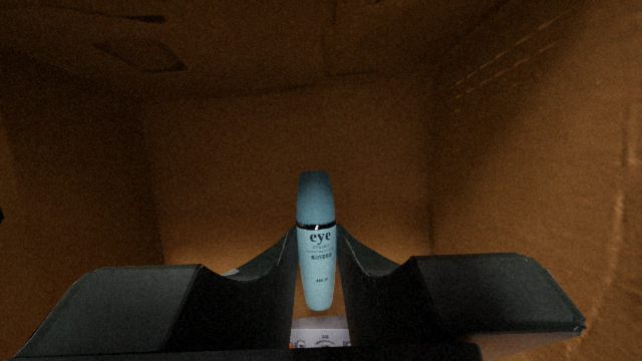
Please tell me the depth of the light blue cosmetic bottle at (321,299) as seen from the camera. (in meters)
0.14 m

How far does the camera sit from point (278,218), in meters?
0.16 m

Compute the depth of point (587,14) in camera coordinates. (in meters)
0.06 m

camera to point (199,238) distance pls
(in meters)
0.16 m

